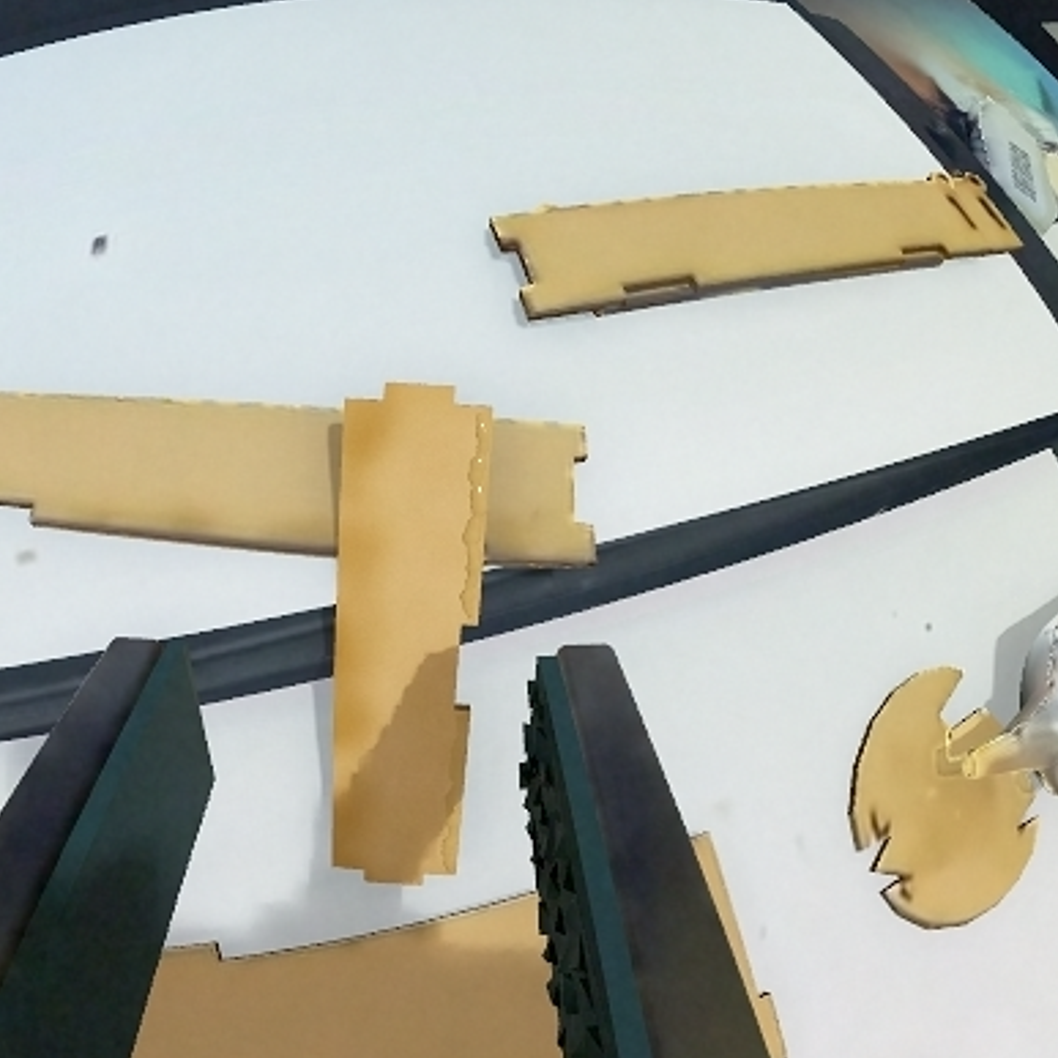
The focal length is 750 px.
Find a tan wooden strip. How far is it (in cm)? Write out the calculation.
Pixel: (389, 490)
Endpoints: (336, 630), (459, 636)
Apparent span = √((459 − 336)² + (636 − 630)²) = 123 px
True span ≈ 1.8 cm
Depth = focal length × true span ÷ apparent span = 750 × 1.8 ÷ 123 = 11.0 cm
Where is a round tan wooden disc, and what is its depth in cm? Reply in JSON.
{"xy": [903, 758], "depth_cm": 12.2}
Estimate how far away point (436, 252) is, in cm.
14.1
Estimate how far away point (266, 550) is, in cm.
11.2
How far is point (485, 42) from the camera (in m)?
0.179
